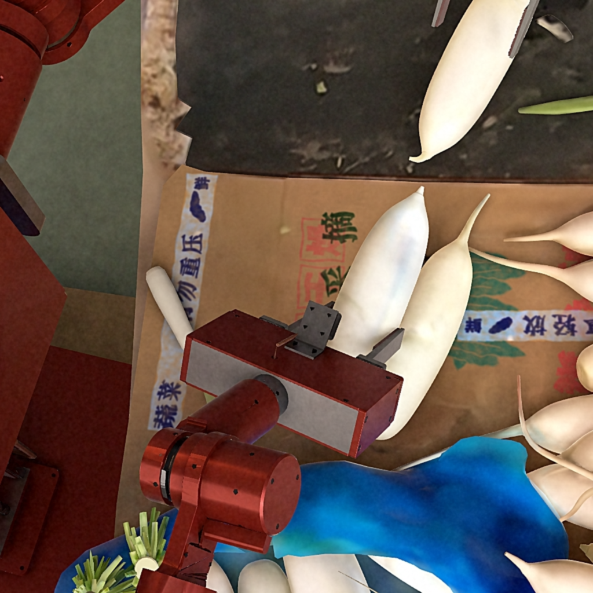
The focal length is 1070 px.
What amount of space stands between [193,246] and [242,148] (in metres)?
0.133

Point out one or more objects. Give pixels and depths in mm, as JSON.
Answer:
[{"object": "slender pale rod", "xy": [175, 319], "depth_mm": 1137}, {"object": "long green bean", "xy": [579, 106], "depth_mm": 1203}, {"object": "white radish", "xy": [581, 280], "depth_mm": 1088}]

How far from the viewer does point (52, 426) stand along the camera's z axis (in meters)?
1.747

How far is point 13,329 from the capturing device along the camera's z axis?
35.33 inches

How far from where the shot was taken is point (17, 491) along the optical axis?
5.435 feet

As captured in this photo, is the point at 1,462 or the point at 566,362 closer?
the point at 1,462

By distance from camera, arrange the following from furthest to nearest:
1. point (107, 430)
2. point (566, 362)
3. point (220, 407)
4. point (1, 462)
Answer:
1. point (107, 430)
2. point (566, 362)
3. point (1, 462)
4. point (220, 407)

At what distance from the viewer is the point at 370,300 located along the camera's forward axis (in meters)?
0.954

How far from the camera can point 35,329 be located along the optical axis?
3.093 ft

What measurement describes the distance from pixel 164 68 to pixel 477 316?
479 millimetres

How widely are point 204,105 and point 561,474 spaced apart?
1.905 feet

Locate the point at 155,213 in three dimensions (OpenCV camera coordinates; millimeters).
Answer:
(-159, -94, 1211)

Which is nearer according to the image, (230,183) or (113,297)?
(230,183)

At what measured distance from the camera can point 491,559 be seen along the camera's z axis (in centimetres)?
95.5

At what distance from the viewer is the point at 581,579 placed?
89.4 cm

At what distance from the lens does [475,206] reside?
3.848ft

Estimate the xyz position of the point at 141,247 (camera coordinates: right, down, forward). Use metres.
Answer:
(-0.173, -0.055, 1.198)

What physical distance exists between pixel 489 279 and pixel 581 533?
27.6 cm
